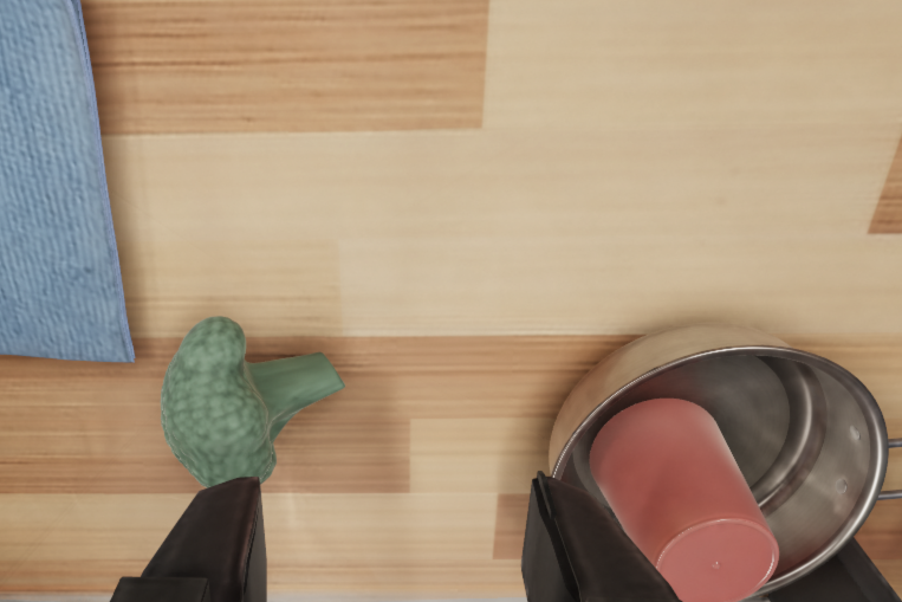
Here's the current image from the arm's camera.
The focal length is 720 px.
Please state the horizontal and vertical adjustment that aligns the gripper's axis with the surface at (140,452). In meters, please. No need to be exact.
Aligning the claw with the surface at (140,452) in gripper coordinates takes 0.08 meters left and 0.04 meters down.
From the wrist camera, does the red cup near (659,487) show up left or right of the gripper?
Right, that's it.
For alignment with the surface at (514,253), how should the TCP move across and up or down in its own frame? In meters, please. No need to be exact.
In gripper coordinates, pointing the fingers straight at the surface at (514,253) calls for a shift of 0.04 meters right and 0.03 meters up.
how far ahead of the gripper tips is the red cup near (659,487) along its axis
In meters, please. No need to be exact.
That'd be 0.05 meters.
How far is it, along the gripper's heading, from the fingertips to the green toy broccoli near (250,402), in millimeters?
The green toy broccoli near (250,402) is 45 millimeters ahead.
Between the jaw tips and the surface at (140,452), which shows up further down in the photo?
In the photo, the jaw tips appear further down.
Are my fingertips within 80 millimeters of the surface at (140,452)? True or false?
false
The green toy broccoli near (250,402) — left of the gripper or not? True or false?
true
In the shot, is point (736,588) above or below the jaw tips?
Point (736,588) appears below the jaw tips in the shot.
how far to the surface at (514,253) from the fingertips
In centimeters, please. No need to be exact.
10 centimeters away.
